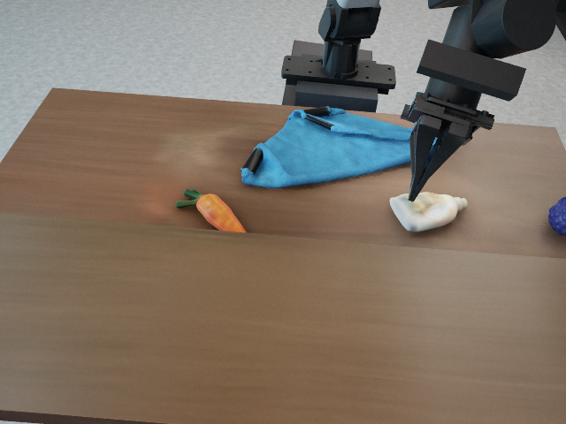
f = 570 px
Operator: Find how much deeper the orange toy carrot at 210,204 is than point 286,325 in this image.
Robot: 0.25 m.
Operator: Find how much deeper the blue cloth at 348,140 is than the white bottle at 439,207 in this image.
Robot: 0.12 m.
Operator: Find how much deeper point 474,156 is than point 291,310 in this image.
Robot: 0.38 m.
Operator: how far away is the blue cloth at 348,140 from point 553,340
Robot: 0.45 m.
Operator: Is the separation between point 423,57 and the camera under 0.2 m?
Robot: No.
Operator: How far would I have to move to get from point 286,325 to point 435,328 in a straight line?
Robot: 0.12 m.
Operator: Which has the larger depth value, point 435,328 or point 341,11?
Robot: Point 341,11.
